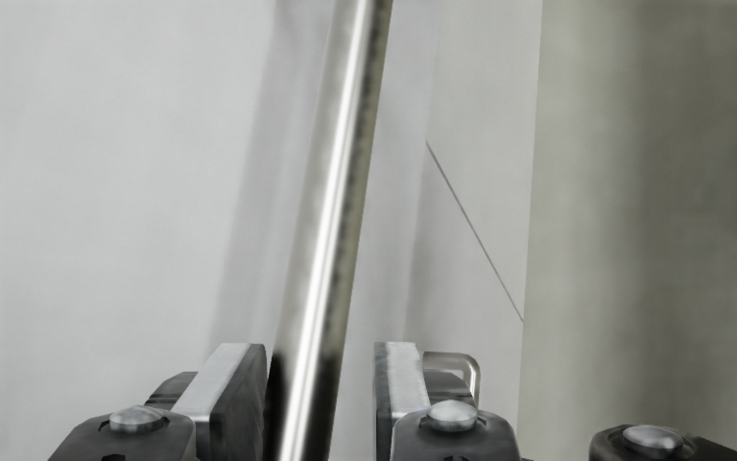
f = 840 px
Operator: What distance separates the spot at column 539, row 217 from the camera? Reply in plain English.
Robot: 102.0 centimeters, roughly.
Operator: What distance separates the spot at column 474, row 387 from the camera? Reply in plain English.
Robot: 50.4 centimeters, roughly.
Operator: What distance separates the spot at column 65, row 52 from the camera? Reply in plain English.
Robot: 12.5 centimeters, roughly.
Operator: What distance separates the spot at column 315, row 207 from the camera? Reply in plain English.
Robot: 13.3 centimeters, roughly.
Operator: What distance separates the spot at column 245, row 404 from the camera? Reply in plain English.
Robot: 10.5 centimeters, roughly.
